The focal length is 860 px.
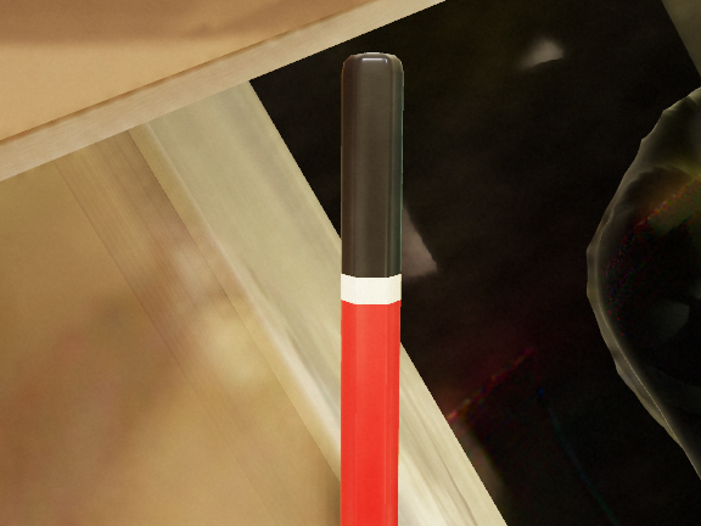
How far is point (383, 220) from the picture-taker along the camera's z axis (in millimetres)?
95

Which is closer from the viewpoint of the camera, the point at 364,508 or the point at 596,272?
the point at 364,508

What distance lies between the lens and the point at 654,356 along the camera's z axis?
47.3cm

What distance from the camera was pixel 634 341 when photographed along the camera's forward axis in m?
0.48

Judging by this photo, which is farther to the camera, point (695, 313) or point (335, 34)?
point (695, 313)

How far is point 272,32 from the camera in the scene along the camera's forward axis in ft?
0.29

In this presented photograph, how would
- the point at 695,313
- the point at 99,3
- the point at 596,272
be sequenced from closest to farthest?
the point at 99,3
the point at 695,313
the point at 596,272

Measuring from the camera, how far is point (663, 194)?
0.47 m

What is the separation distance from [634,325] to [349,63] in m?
0.41

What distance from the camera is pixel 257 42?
0.292ft

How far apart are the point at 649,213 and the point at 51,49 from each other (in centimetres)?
42.8

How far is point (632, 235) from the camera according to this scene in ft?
1.52

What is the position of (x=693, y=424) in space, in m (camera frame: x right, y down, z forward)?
(0.189, 0.089, 0.479)

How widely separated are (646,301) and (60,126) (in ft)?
1.40

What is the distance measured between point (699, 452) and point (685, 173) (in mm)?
156

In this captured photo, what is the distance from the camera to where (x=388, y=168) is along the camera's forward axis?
9.4cm

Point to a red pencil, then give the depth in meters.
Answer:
(370, 203), 0.095 meters

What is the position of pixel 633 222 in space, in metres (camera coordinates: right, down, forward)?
(0.152, -0.022, 0.465)
